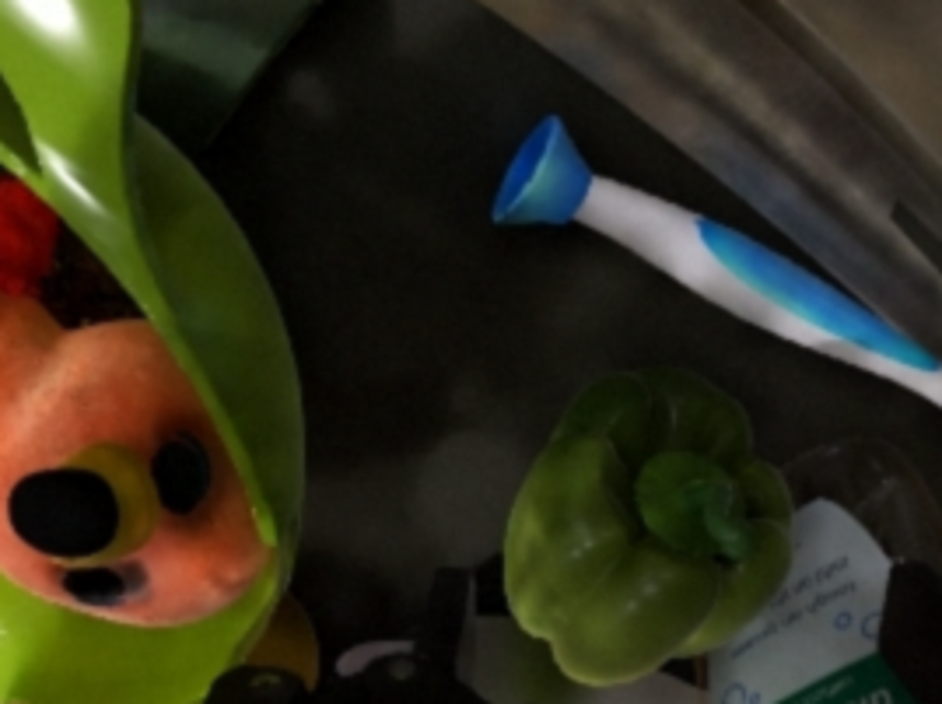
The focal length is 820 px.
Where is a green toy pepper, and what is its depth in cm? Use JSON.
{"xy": [611, 523], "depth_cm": 18.5}
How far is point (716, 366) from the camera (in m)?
0.23
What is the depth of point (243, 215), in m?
0.21
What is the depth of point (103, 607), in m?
0.17
